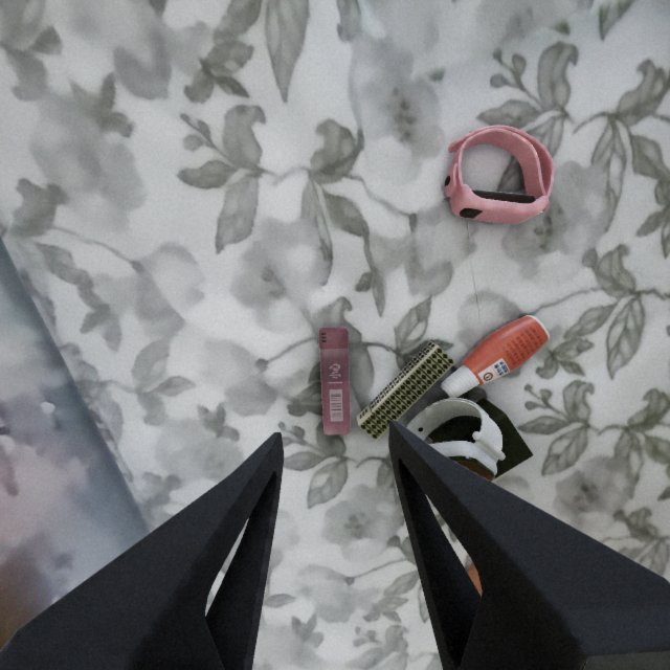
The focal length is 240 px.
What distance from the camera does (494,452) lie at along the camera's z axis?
0.464ft

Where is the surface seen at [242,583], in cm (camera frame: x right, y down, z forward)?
(-2.7, 7.4, 7.2)

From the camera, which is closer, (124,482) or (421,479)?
(421,479)

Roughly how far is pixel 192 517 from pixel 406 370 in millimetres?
147

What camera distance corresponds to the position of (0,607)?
12.8 cm

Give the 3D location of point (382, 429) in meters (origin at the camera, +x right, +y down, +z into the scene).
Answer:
(0.034, 0.068, 0.175)

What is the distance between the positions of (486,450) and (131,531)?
0.27m

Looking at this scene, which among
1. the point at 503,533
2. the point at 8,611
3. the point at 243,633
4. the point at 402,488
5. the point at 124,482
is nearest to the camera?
the point at 503,533

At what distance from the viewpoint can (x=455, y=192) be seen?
15.1cm

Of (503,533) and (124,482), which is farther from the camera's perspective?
(124,482)

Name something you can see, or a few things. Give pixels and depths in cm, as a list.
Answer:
- red glue bottle (519,332): 16.1 cm
- pink rectangular bar (338,385): 17.3 cm
- pink band watch (508,140): 14.7 cm
- patterned rectangular block (438,361): 16.6 cm

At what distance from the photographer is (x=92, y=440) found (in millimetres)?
183

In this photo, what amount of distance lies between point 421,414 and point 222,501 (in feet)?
0.50

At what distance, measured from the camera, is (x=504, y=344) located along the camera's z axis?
0.16m

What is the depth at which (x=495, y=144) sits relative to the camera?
153mm

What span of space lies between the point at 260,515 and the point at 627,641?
8.7cm

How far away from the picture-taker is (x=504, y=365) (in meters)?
0.16

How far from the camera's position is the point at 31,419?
0.510 feet
